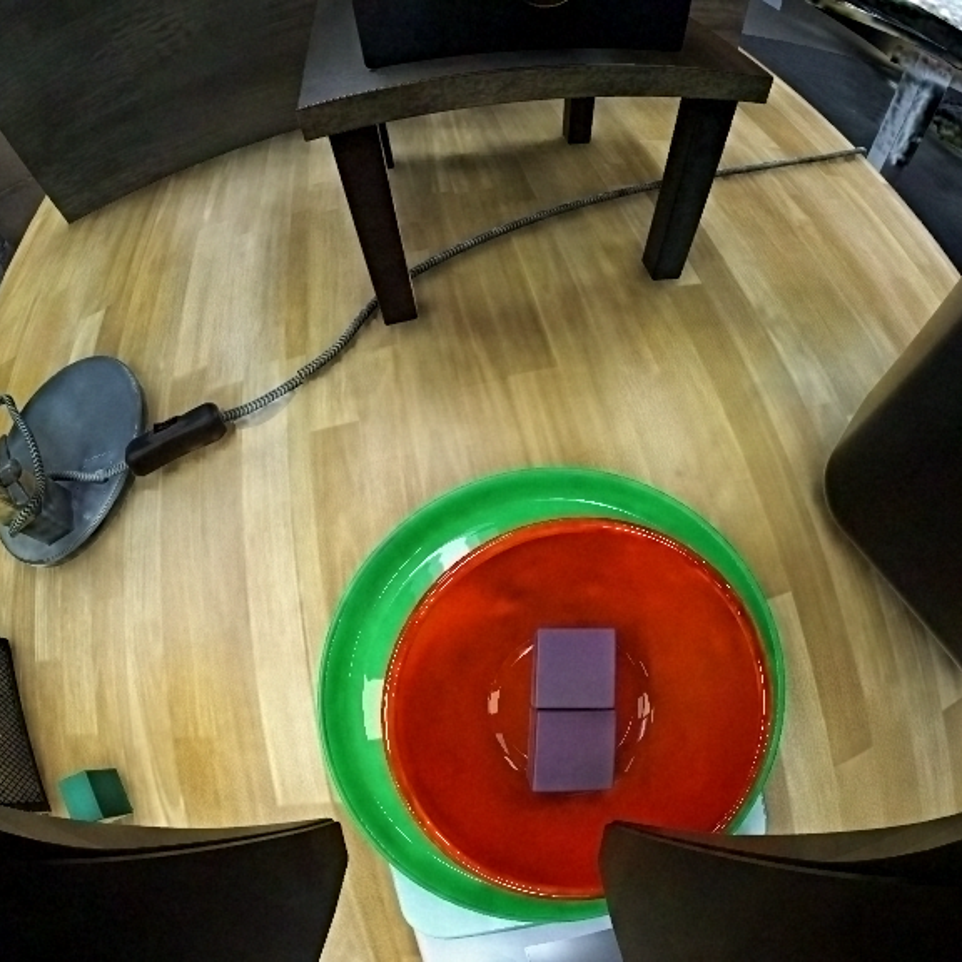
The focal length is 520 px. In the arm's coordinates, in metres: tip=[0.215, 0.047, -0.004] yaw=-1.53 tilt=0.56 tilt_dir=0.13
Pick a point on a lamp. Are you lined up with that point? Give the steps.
Lamp: at (65, 458)
Where the gripper would land: (490, 768)
Error right in the picture ≈ -0.263 m
Error up in the picture ≈ 0.138 m
Picture right, in the arm's axes = (cos(yaw), sin(yaw)) = (cos(-1.53), sin(-1.53)) = (0.041, -0.999)
Picture up, in the arm's axes = (-sin(yaw), cos(yaw)) = (0.999, 0.041)
Move = error right × picture right + error up × picture up = -0.263 × (0.041, -0.999) + 0.138 × (0.999, 0.041) = (0.127, 0.268) m
Target = tip + move = (0.215, 0.047) + (0.127, 0.268) = (0.342, 0.315) m
Distance to move = √(0.127² + 0.268²) = 0.297 m
Lined up (within 0.02 m)? 0.297 ≥ 0.02, so no
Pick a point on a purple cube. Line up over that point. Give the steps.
Purple cube: at (568, 762)
Where the gripper would land: (490, 768)
Error right in the picture ≈ 0.024 m
Error up in the picture ≈ 0.005 m
Picture right, in the arm's axes = (cos(yaw), sin(yaw)) = (cos(-1.53), sin(-1.53)) = (0.041, -0.999)
Picture up, in the arm's axes = (-sin(yaw), cos(yaw)) = (0.999, 0.041)
Move = error right × picture right + error up × picture up = 0.024 × (0.041, -0.999) + 0.005 × (0.999, 0.041) = (0.006, -0.024) m
Target = tip + move = (0.215, 0.047) + (0.006, -0.024) = (0.221, 0.023) m
Distance to move = √(0.006² + (-0.024)²) = 0.025 m
Lined up to begin with (within 0.02 m)? 0.025 ≥ 0.02, so no
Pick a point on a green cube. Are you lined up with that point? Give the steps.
Green cube: at (84, 802)
Where the gripper would land: (490, 768)
Error right in the picture ≈ -0.197 m
Error up in the picture ≈ -0.052 m
Picture right, in the arm's axes = (cos(yaw), sin(yaw)) = (cos(-1.53), sin(-1.53)) = (0.041, -0.999)
Picture up, in the arm's axes = (-sin(yaw), cos(yaw)) = (0.999, 0.041)
Move = error right × picture right + error up × picture up = -0.197 × (0.041, -0.999) + (-0.052) × (0.999, 0.041) = (-0.060, 0.195) m
Target = tip + move = (0.215, 0.047) + (-0.060, 0.195) = (0.155, 0.242) m
Distance to move = √((-0.060)² + 0.195²) = 0.204 m
Lined up (within 0.02 m)? 0.204 ≥ 0.02, so no
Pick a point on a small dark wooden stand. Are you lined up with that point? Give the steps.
Small dark wooden stand: at (713, 84)
Where the gripper would land: (490, 768)
Error right in the picture ≈ 0.097 m
Error up in the picture ≈ 0.238 m
Picture right, in the arm's axes = (cos(yaw), sin(yaw)) = (cos(-1.53), sin(-1.53)) = (0.041, -0.999)
Picture up, in the arm's axes = (-sin(yaw), cos(yaw)) = (0.999, 0.041)
Move = error right × picture right + error up × picture up = 0.097 × (0.041, -0.999) + 0.238 × (0.999, 0.041) = (0.242, -0.087) m
Target = tip + move = (0.215, 0.047) + (0.242, -0.087) = (0.457, -0.040) m
Distance to move = √(0.242² + (-0.087)²) = 0.257 m
Lined up (within 0.02 m)? 0.257 ≥ 0.02, so no
